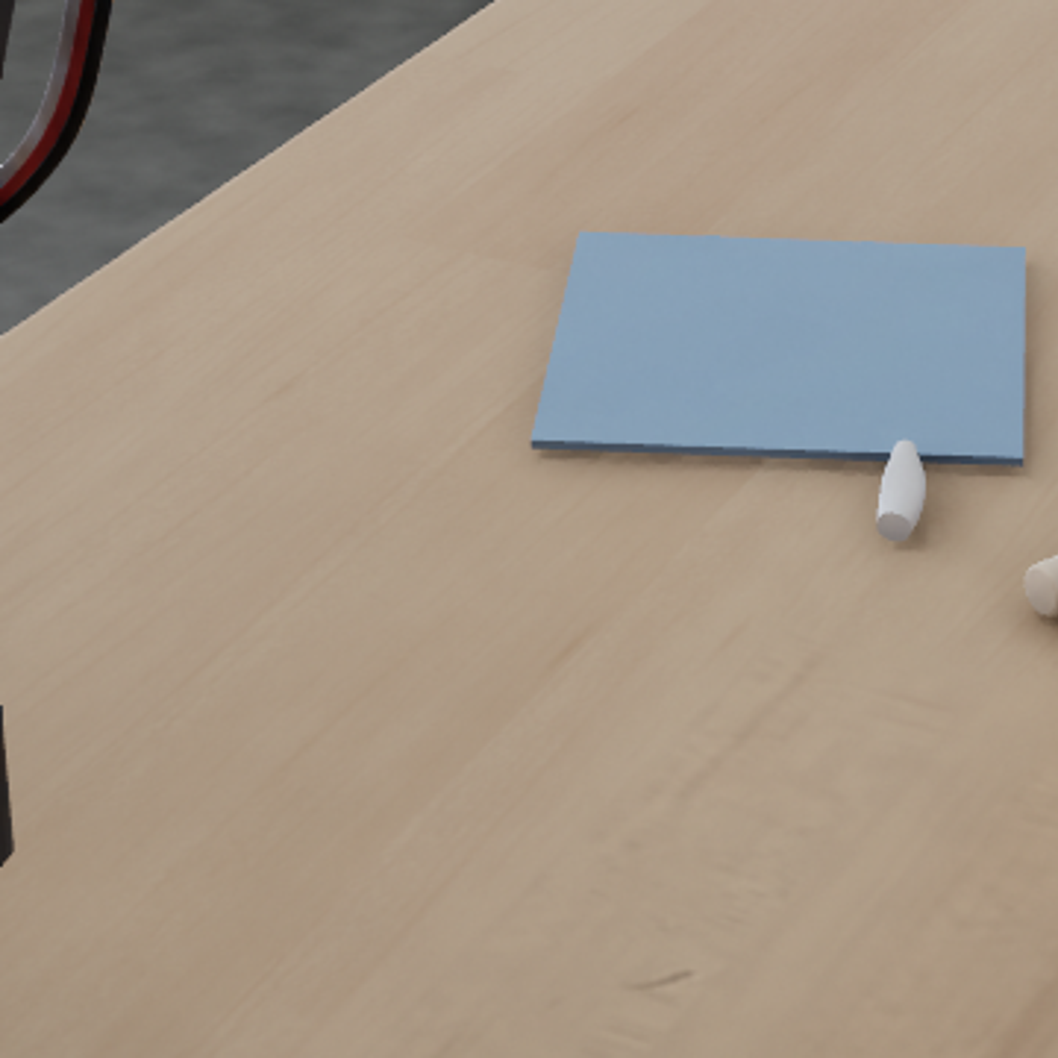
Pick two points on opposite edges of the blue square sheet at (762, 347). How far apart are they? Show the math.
Actual span ≈ 7.6 cm
Opposite edges: (555, 340), (1022, 356)
Span in the image = √((1022 − 555)² + (356 − 340)²) = 467 px
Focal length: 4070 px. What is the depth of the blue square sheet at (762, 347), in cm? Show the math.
Depth = focal length × actual span ÷ span in the image = 4070 × 7.6 ÷ 467 = 66.2 cm
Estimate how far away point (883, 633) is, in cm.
58.5
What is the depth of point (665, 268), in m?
0.682
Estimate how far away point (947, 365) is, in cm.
65.4
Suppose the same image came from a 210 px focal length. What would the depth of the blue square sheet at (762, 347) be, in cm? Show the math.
Depth = focal length × actual span ÷ span in the image = 210 × 7.6 ÷ 467 = 3.4 cm
